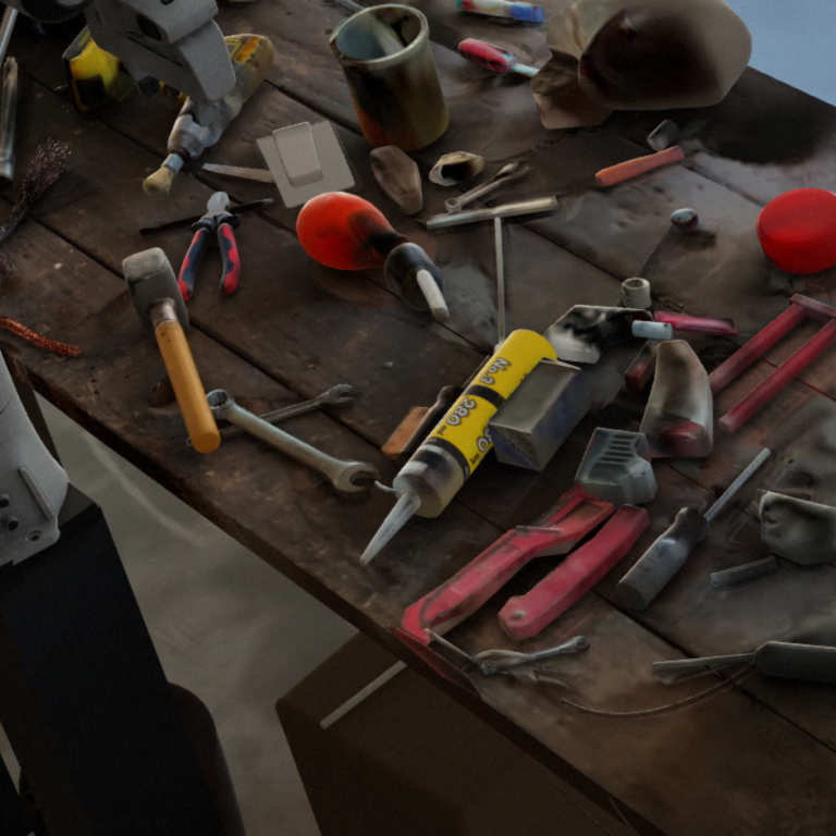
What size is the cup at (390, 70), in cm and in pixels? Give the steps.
Real span ≈ 16.4 cm
Edges: (370, 7), (417, 149)
Span in the image = √((417 − 370)² + (149 − 7)²) = 150 px
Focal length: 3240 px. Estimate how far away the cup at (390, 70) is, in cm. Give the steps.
Depth = focal length × real span / span in the image = 3240 × 16.4 / 150 = 354.2 cm
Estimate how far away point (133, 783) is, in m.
3.445
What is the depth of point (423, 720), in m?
3.491
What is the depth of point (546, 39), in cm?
357.2
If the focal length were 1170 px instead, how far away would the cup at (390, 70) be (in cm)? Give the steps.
Depth = focal length × real span / span in the image = 1170 × 16.4 / 150 = 127.9 cm
